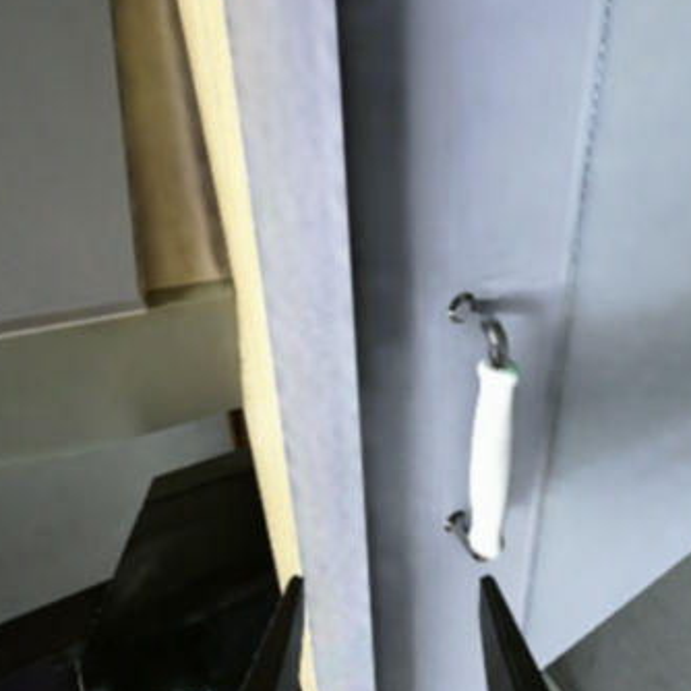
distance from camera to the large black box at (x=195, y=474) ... 108.1 cm.
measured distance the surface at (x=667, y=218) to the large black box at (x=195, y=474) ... 109.2 cm.
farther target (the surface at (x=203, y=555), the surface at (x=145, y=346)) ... The surface at (x=203, y=555).
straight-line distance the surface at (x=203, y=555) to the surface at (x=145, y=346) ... 56.2 cm.
